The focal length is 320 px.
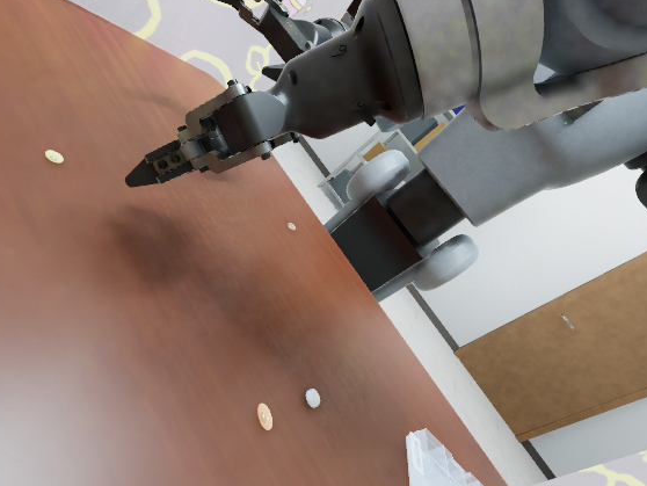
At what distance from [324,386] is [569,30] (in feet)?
1.023

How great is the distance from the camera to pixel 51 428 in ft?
0.489

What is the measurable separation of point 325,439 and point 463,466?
0.270 m

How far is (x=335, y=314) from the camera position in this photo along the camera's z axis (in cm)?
41.3

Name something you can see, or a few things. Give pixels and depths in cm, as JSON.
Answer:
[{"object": "clear plastic compartment box", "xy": [441, 480], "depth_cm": 33.5}]

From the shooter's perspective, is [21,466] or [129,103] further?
[129,103]

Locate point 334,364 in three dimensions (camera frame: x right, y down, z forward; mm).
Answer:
(12, 132, 346)

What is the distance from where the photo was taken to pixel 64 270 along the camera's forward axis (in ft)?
0.636

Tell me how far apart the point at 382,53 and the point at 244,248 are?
0.250 metres

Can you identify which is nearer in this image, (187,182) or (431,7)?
(431,7)

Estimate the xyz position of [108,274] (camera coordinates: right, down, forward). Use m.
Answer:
(-0.147, 0.021, 0.214)

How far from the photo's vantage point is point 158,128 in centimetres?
36.2

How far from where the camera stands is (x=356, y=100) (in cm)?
16.9

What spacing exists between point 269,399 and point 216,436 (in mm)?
55

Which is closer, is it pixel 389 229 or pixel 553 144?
pixel 553 144

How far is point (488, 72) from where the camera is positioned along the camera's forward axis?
14.9 cm

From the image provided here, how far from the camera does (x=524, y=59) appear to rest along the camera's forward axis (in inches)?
5.75

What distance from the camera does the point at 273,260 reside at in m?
0.378
